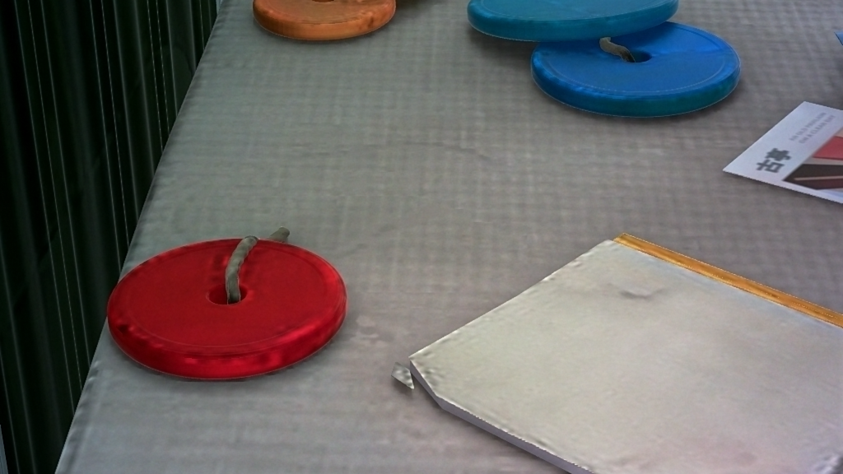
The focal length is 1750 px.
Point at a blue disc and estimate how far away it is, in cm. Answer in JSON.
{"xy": [671, 68], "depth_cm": 91.6}
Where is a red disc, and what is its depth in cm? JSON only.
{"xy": [179, 317], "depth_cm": 70.7}
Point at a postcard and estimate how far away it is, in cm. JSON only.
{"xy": [797, 158], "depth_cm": 84.3}
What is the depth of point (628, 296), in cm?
72.5
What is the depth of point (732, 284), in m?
0.731
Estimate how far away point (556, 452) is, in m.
0.631
